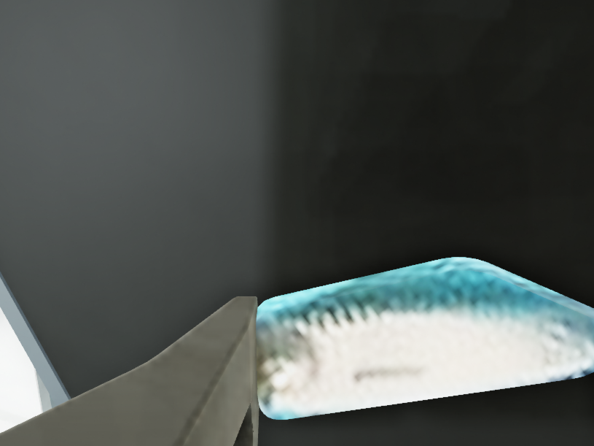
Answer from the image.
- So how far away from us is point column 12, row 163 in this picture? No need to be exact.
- 13 centimeters.
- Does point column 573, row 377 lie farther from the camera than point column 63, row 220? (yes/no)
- No.
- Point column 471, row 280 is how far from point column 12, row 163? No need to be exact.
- 7 centimeters.
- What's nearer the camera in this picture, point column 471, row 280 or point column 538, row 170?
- Point column 471, row 280.
